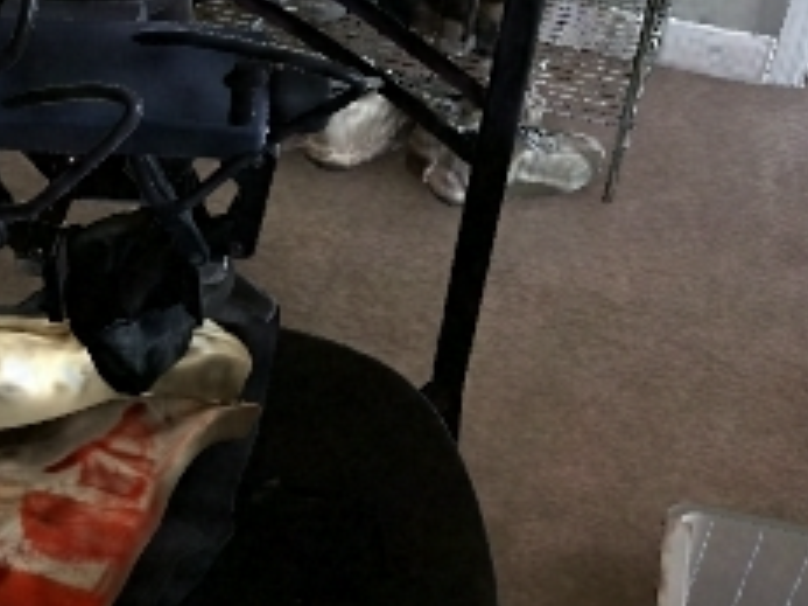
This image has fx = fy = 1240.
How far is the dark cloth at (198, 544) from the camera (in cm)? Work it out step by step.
Actual span ≈ 3.8 cm
Edge pixels: (161, 523), (219, 556)
Apparent span = √((219 − 161)² + (556 − 523)²) = 67 px
Distance = focal length × actual span / apparent span = 1240 × 3.8 / 67 = 70.3 cm
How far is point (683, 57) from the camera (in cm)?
211.6
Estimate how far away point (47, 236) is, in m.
0.54
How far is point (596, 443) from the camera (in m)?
1.49
